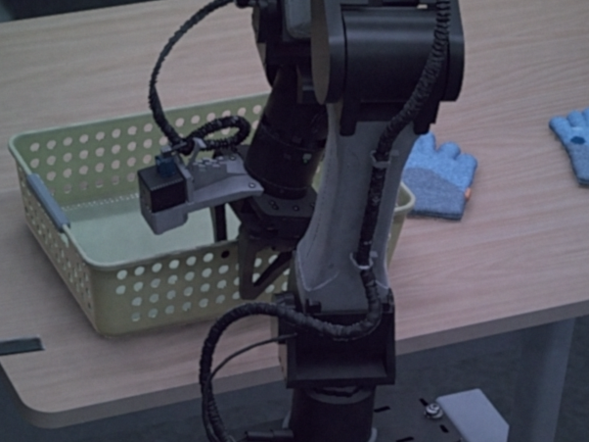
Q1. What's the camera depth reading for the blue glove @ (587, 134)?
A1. 2.26 m.

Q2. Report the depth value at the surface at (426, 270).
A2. 2.08 m.

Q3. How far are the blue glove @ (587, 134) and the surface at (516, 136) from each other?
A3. 0.07 m.

